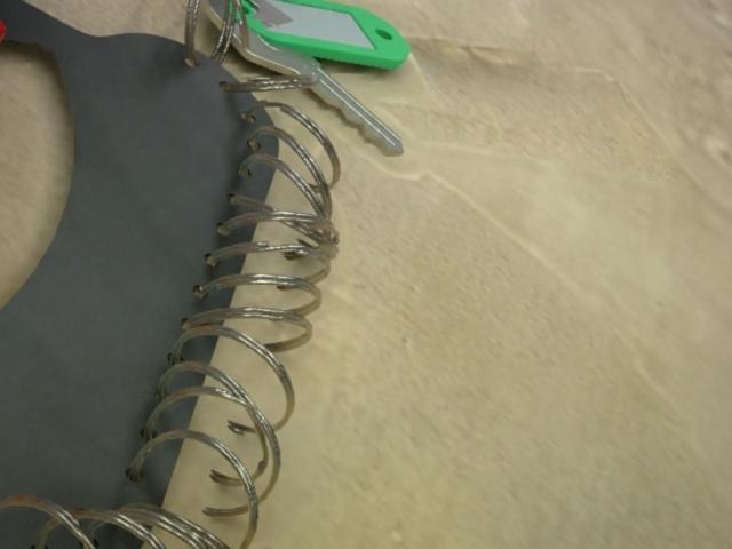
Find which of point <659, 178> and the keyring holder at <50, 426> lies farther from the camera. Answer: point <659, 178>
distance camera the key at <299, 24>
[cm] No need to be exact. Answer: 44
State how much farther from the camera point <661, 370> is than point <134, 444>. [cm] No need to be exact. Answer: 10
Distance of point <205, 74> from the lens? [cm] No need to be exact. Answer: 41
Please report how much more distance separates the camera from point <549, 178> than from point <291, 342>. [cm] No need to be exact. Answer: 10
Please determine how far apart point <142, 164> and the key at <299, 24> are. [cm] No need to be exact. Answer: 8
Find the distance between point <142, 164> and the camera. [cm] No need to be exact. Answer: 38
What is the true 3D distance from the keyring holder at <50, 426> to point <659, 178>? [cm] No need to be exact. Answer: 22
